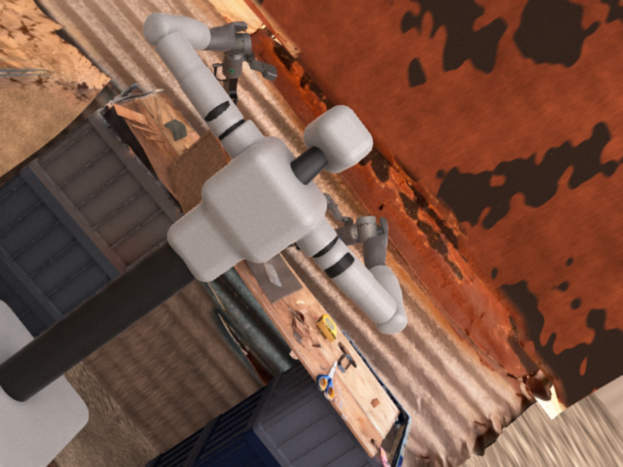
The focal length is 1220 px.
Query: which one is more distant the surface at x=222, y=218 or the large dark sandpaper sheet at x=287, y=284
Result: large dark sandpaper sheet at x=287, y=284
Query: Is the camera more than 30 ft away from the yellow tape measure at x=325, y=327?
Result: No
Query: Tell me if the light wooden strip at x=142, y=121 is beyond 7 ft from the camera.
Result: Yes
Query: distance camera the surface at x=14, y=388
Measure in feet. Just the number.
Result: 11.2
